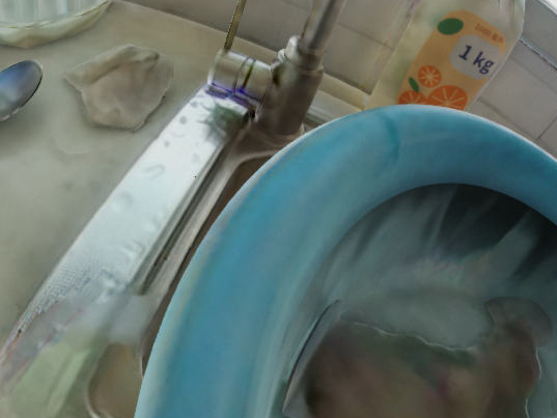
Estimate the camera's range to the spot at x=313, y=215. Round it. about 4 inches
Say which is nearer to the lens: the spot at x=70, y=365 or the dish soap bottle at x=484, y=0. the spot at x=70, y=365
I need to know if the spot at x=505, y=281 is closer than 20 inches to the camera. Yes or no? yes
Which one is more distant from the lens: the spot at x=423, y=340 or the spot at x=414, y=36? the spot at x=414, y=36
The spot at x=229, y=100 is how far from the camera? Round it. about 14 inches
